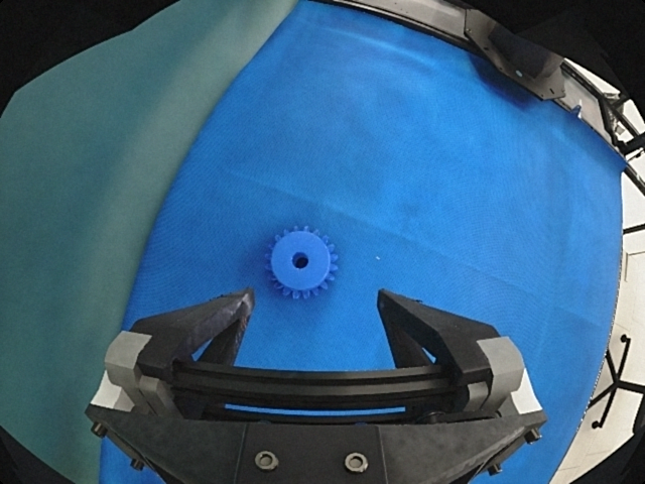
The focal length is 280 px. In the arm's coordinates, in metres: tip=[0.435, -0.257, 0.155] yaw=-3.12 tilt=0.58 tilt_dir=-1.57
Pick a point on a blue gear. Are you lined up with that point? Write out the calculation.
Blue gear: pixel (280, 266)
Going straight down, the gripper lands at: (316, 290)
Error right in the picture ≈ -0.030 m
Error up in the picture ≈ 0.020 m
Picture right, in the arm's axes = (cos(yaw), sin(yaw)) = (cos(-3.12), sin(-3.12)) = (-1.000, -0.022)
Picture up, in the arm's axes = (-sin(yaw), cos(yaw)) = (0.022, -1.000)
Move = error right · picture right + error up · picture up = -0.030 · (-1.000, -0.022) + 0.020 · (0.022, -1.000) = (0.030, -0.019) m
Target = tip + move = (0.435, -0.257) + (0.030, -0.019) = (0.465, -0.276) m
Length of the move = √(0.030² + (-0.019)²) = 0.036 m
Lined up (within 0.02 m)? 0.036 ≥ 0.02, so no
